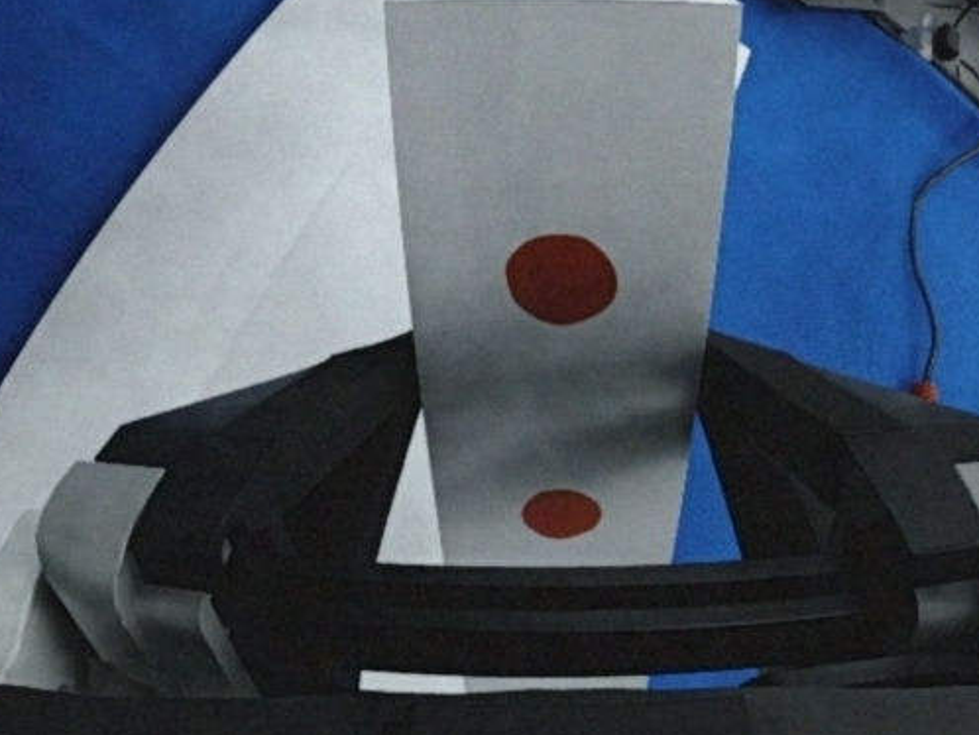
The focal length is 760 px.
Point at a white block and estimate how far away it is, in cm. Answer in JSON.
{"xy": [582, 431], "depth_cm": 15.0}
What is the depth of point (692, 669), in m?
0.080
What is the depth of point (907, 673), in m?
0.066
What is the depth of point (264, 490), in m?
0.087
